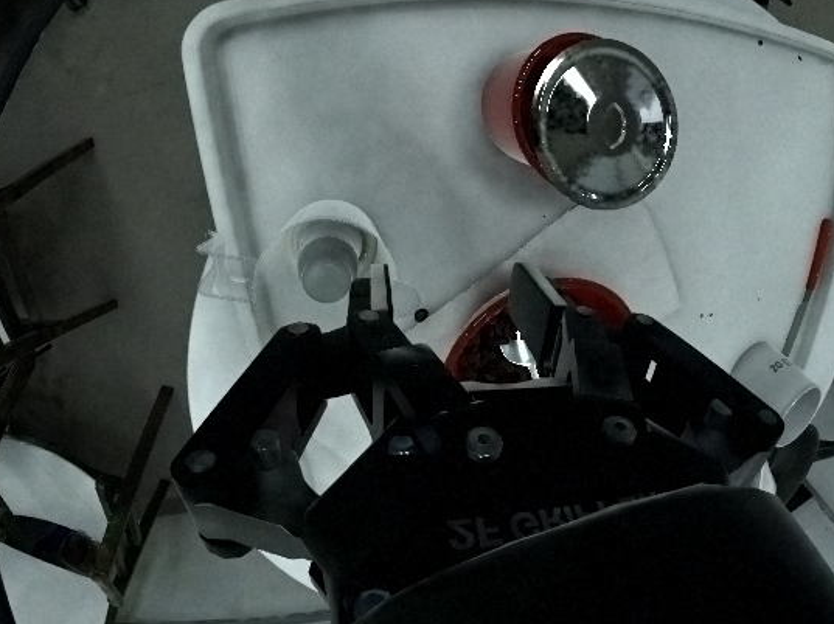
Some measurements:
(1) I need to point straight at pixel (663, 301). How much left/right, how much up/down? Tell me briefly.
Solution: Move 23.8 centimetres right and 8.3 centimetres down.
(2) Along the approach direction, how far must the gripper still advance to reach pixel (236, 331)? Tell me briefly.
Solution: I'd say 15.7 centimetres.
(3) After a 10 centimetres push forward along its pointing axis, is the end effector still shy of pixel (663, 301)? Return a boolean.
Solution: True
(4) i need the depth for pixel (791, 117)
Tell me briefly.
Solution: About 26.6 centimetres from the camera.
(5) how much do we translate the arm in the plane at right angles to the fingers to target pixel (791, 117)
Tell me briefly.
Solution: Go 38.1 centimetres right and 10.9 centimetres up.
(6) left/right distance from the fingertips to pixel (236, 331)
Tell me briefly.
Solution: About 13.4 centimetres left, I think.
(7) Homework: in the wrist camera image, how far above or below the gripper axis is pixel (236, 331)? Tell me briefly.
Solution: Roughly 11.3 centimetres down.
